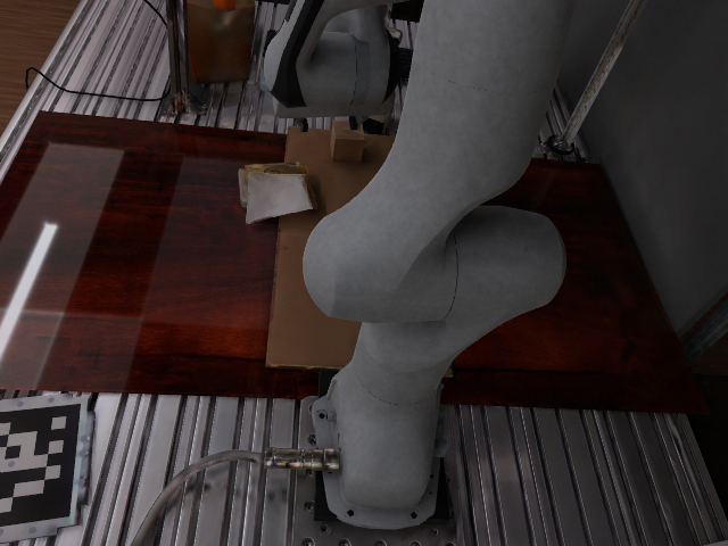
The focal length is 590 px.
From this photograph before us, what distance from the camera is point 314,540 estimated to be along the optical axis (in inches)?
28.62

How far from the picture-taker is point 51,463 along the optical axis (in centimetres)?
74.9

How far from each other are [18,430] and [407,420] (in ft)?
1.667

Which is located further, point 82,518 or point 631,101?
point 631,101

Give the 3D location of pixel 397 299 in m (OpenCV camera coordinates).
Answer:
(0.029, 0.023, 0.515)

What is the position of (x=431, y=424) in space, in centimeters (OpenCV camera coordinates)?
(8.4, 18.8, 72.8)

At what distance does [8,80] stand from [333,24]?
2122 millimetres

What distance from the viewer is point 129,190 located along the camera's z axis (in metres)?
1.068

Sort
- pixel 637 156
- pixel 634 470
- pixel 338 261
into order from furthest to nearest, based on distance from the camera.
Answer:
pixel 637 156 > pixel 634 470 > pixel 338 261

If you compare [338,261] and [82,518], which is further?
[82,518]

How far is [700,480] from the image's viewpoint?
884mm

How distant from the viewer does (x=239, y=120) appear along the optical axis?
1.259 metres

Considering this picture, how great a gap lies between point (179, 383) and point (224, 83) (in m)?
0.763

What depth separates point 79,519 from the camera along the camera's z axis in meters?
0.714

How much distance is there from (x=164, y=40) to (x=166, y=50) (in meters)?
0.065

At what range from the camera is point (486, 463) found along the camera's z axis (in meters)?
0.840

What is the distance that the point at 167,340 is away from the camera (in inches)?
34.96
